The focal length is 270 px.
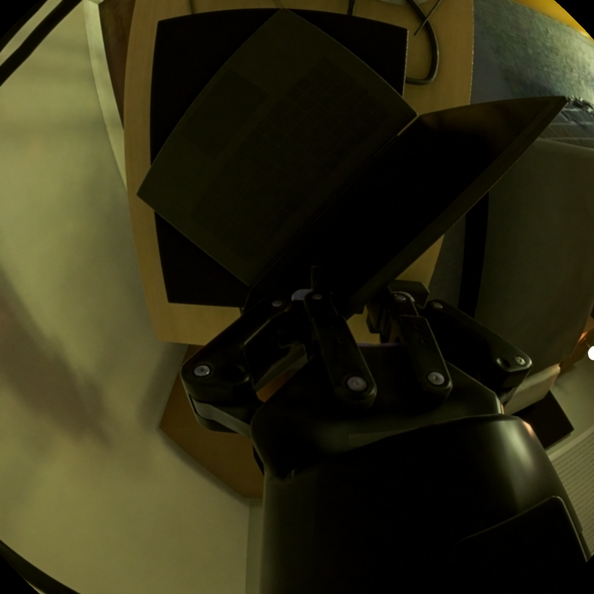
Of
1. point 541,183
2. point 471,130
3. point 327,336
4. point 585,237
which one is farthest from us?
point 585,237

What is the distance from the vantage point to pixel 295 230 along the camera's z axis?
351 mm

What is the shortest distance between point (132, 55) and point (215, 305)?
19.73 inches

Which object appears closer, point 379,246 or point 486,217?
point 379,246

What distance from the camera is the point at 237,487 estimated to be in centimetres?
142.6

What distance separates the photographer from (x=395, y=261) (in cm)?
12.7

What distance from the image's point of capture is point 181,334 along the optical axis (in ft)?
1.997

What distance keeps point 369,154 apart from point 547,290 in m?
1.396

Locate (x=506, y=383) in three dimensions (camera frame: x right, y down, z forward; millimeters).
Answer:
(78, 32, 77)

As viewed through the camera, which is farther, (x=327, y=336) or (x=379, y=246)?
(x=379, y=246)

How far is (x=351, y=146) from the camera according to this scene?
0.292 metres

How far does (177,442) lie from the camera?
107.2 cm

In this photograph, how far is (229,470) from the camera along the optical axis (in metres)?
1.245

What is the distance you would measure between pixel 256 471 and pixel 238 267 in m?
1.312

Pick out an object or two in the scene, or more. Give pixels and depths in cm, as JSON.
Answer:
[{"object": "laptop", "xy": [341, 116], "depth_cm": 27.4}]

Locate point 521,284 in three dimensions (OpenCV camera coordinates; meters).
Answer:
(1.059, -0.060, 0.968)

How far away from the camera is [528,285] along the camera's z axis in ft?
3.170

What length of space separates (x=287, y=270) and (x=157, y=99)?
0.311 m
